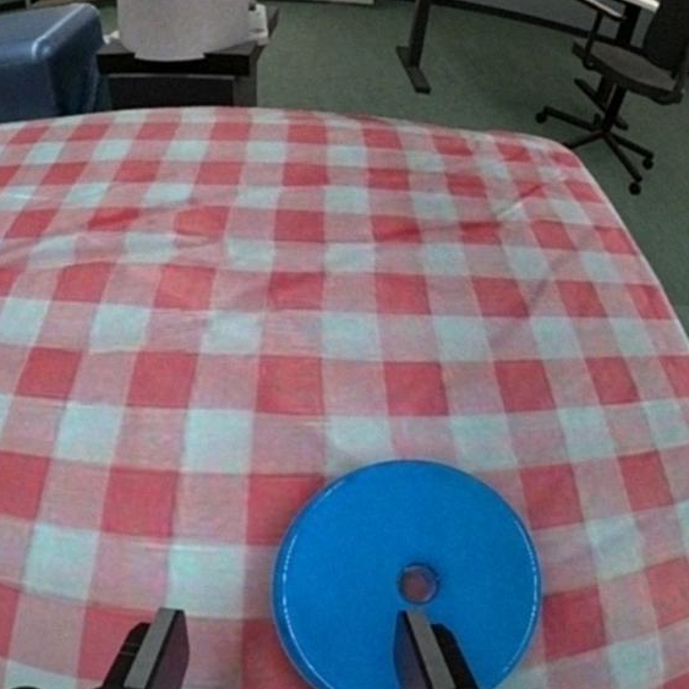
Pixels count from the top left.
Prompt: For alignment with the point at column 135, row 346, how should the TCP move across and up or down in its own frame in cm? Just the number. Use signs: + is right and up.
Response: -8.1, 7.2

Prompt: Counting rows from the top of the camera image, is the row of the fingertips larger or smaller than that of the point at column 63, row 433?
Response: larger

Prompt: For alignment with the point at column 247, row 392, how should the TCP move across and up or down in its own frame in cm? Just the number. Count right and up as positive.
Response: -2.1, 5.3

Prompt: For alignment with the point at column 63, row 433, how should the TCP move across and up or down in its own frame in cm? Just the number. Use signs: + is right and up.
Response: -10.7, 3.4

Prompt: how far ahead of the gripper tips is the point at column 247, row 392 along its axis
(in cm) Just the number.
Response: 10.8

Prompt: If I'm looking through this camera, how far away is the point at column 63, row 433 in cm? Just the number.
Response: 20.6

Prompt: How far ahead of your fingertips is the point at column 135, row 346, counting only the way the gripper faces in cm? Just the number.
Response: 12.4

